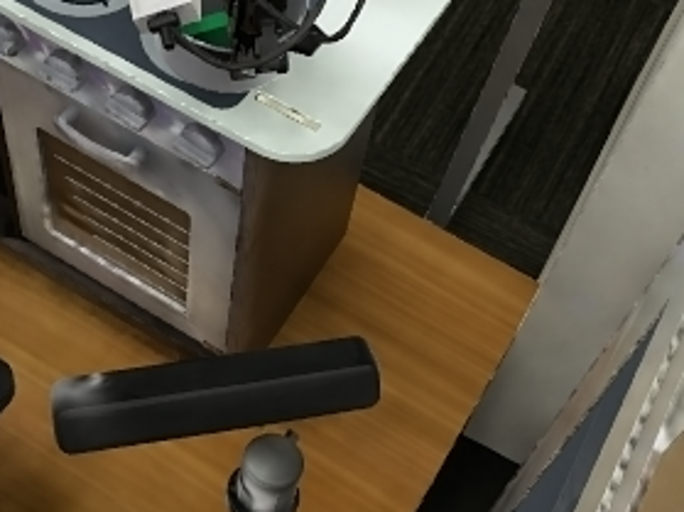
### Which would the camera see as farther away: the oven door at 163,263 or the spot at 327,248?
the spot at 327,248

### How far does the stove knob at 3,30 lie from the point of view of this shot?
approx. 42.1 inches

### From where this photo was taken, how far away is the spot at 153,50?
approx. 40.5 inches

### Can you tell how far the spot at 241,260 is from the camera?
approx. 46.0 inches

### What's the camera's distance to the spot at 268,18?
approx. 32.6 inches

